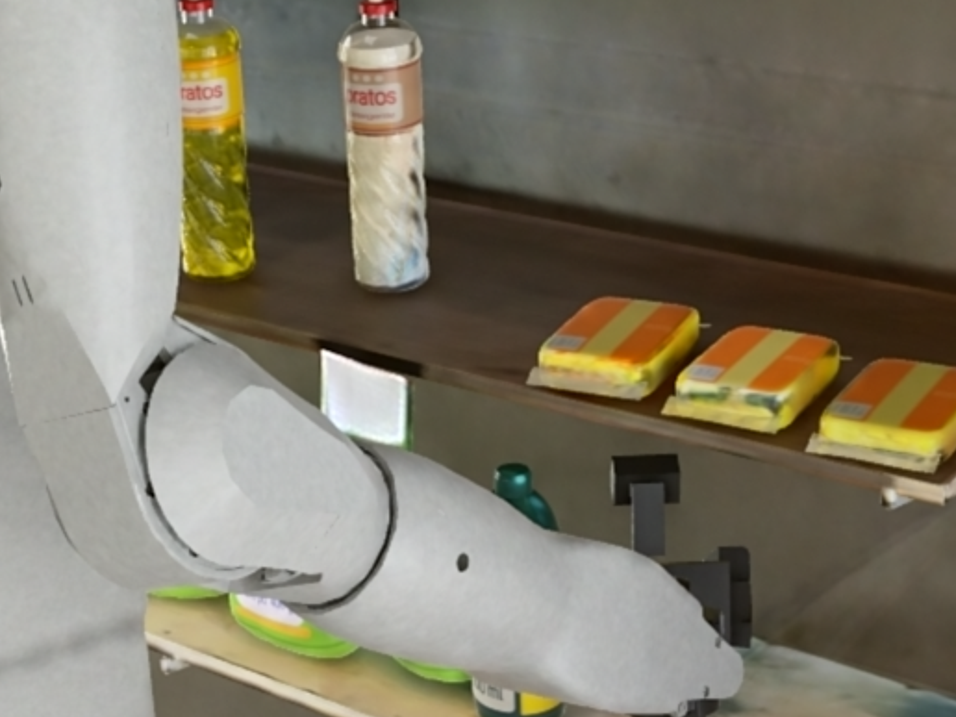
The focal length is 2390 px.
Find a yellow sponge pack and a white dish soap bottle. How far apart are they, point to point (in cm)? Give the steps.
Yellow sponge pack: pixel (932, 408), depth: about 155.3 cm
White dish soap bottle: pixel (380, 75), depth: about 182.2 cm
Difference across the image: about 42.5 cm
Depth difference = 182.2 - 155.3 = 26.9 cm
Straight-line distance = sqrt(difference across the image^2 + depth difference^2) = sqrt(42.5^2 + 26.9^2) = 50.3 cm
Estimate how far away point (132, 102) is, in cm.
108.9
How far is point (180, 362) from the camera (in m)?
1.117
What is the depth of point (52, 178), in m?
1.081
